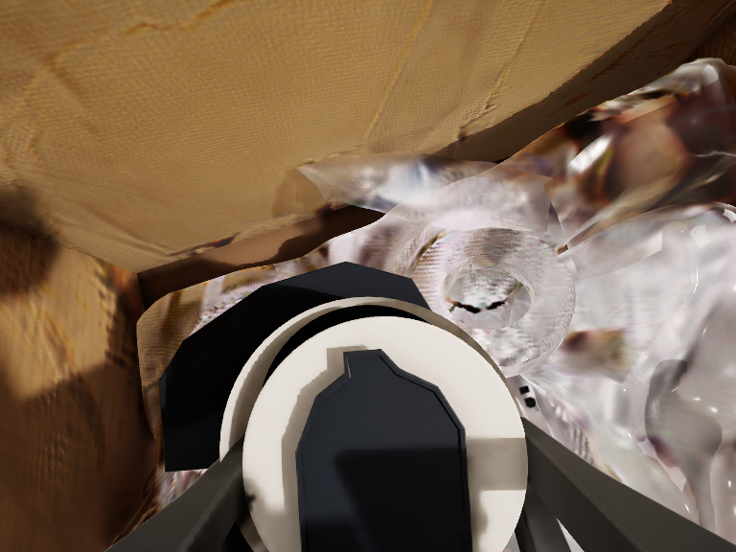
the spot at pixel (495, 450) distance from viewpoint	9.0 cm
depth at the spot at pixel (507, 516)	8.9 cm
range delta the spot at pixel (368, 254) minus the spot at pixel (551, 304)	2.7 cm
farther from lens, the spot at pixel (343, 291) or the spot at pixel (537, 87)	The spot at pixel (537, 87)
the spot at pixel (423, 393) depth	8.7 cm
d(the spot at pixel (551, 304), the spot at pixel (507, 516))	9.3 cm
Distance (the spot at pixel (368, 254), the spot at pixel (495, 450))	11.3 cm
distance from the spot at pixel (343, 291) to the spot at pixel (423, 393)	4.7 cm
